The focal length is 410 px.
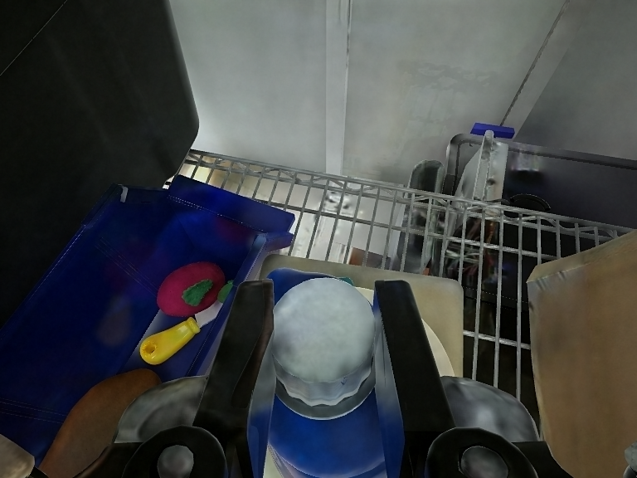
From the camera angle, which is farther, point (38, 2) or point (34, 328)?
point (34, 328)

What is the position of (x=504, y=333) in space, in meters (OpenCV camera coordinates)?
(0.341, 0.172, 0.745)

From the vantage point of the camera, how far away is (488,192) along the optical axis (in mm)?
640

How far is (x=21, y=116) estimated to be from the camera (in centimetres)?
26.0

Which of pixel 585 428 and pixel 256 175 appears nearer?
pixel 585 428

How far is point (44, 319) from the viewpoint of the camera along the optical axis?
287mm

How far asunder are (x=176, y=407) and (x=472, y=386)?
0.147 feet

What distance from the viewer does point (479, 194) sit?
0.614 meters

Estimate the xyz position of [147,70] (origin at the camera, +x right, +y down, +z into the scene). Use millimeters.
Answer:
(-154, -151, 365)

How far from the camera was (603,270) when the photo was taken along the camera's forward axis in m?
0.339

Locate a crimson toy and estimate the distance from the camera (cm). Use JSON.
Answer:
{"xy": [192, 299], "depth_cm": 35.2}

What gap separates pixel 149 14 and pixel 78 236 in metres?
0.199

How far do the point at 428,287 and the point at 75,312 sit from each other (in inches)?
10.53

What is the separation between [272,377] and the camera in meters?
0.079

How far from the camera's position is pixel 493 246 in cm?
44.3

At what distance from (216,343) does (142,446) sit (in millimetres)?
226

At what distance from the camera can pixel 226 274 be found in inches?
16.64

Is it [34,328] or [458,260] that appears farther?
[458,260]
